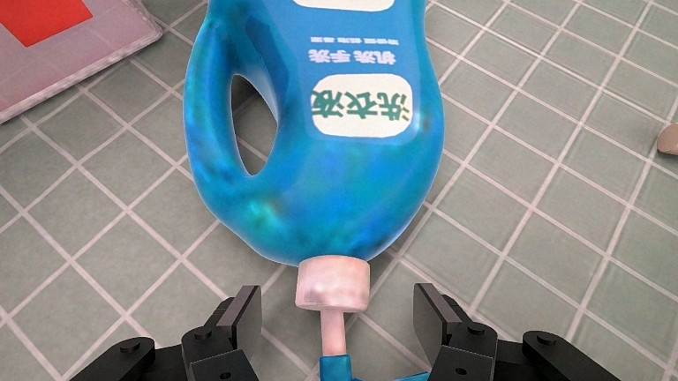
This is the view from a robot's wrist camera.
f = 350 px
Question: How far must the jaws travel forward to reach the level of the spot at pixel (127, 282), in centimeters? No need to be exact.
Answer: ~4 centimeters

Question: For alignment with the spot at pixel (636, 227), would you move the gripper left or right?
Answer: right

Question: Is the spot at pixel (127, 282) on the gripper's right or left side?
Answer: left

